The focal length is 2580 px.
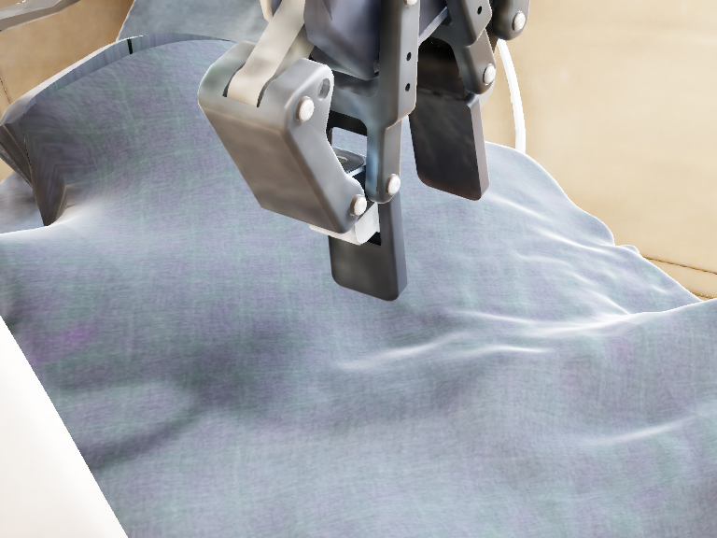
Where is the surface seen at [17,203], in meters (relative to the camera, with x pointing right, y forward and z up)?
(-0.120, 0.911, 0.023)

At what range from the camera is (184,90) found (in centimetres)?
82.2

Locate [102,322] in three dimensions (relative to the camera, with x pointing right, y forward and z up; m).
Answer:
(-0.073, 0.735, -0.015)

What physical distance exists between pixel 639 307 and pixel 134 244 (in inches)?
6.11

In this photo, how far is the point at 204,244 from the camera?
2.510ft

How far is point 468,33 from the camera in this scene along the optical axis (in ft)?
2.30

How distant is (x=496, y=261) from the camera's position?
78.3 centimetres

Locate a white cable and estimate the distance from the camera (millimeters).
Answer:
(512, 87), 933 millimeters

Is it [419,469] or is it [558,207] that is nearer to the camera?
[419,469]

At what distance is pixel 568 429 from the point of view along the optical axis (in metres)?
0.72

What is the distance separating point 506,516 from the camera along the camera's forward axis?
0.70 metres

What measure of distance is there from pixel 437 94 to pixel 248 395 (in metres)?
0.10

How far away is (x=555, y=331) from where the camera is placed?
74.9 centimetres

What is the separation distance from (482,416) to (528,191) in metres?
0.14

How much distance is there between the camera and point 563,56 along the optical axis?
0.95 m

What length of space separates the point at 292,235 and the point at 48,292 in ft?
0.26

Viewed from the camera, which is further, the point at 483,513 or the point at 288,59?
the point at 483,513

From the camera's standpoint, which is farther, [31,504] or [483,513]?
[483,513]
